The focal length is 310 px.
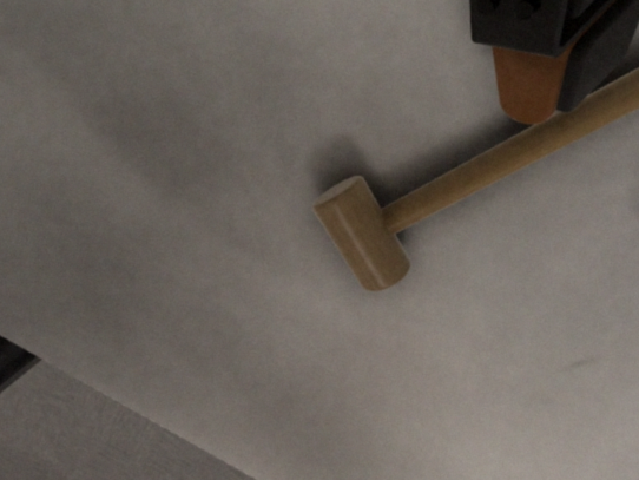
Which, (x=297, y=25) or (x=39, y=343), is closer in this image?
(x=297, y=25)

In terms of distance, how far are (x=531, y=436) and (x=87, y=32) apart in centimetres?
30.3

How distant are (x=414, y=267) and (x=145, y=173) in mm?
140

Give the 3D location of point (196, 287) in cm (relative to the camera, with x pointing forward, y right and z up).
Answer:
(17.3, -7.1, -2.7)

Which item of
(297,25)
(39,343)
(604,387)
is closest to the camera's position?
(297,25)

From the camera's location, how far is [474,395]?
0.589ft

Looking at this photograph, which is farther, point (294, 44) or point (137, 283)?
point (137, 283)

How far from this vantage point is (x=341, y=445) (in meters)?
0.211

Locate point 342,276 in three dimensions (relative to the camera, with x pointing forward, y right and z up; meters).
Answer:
(0.159, 0.011, -0.018)

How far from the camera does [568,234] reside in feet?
0.452

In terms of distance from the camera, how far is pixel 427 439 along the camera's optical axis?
0.198 metres

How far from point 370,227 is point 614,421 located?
0.174 m

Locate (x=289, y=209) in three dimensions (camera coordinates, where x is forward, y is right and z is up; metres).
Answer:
(0.148, -0.015, 0.015)

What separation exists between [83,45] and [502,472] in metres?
0.322

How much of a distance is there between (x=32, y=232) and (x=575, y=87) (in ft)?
0.829

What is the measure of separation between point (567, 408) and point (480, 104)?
0.166 meters

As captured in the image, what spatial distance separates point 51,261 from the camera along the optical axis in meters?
0.179

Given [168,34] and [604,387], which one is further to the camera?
[604,387]

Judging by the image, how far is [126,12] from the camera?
0.397 ft

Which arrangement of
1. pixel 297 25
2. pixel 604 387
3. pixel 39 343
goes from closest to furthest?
pixel 297 25 → pixel 604 387 → pixel 39 343

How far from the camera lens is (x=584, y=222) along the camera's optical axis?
135mm

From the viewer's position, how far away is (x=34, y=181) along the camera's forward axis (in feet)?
0.519

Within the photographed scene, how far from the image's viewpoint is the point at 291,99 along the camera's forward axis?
12.8 centimetres
